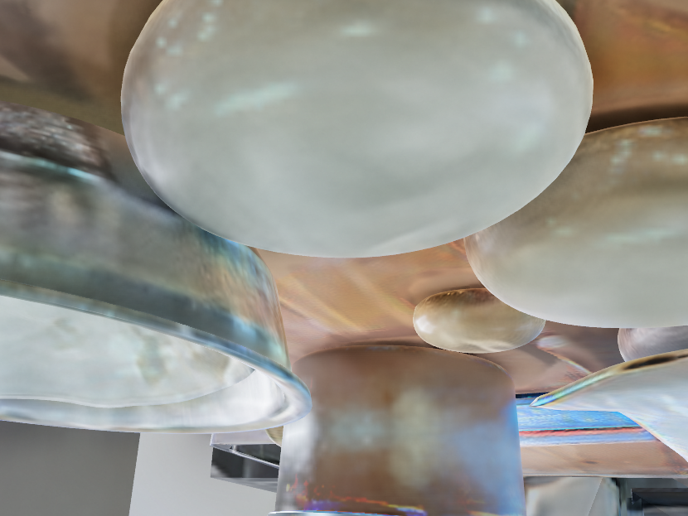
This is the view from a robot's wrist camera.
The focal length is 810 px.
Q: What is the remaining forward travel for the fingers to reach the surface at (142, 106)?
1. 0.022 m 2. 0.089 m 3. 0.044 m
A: 2.
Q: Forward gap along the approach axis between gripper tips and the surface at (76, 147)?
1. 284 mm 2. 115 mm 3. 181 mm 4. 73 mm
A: 2.
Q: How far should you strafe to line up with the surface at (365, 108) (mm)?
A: Right by 17 mm
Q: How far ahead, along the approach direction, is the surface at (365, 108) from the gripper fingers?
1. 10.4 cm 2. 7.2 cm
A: 2.
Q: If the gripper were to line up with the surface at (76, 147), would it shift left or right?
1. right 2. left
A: 2.
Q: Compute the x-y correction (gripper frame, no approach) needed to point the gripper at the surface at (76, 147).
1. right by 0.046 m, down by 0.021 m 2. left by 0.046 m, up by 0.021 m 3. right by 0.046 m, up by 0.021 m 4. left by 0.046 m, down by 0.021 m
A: 4.
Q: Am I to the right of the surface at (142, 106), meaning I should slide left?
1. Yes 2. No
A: 1.
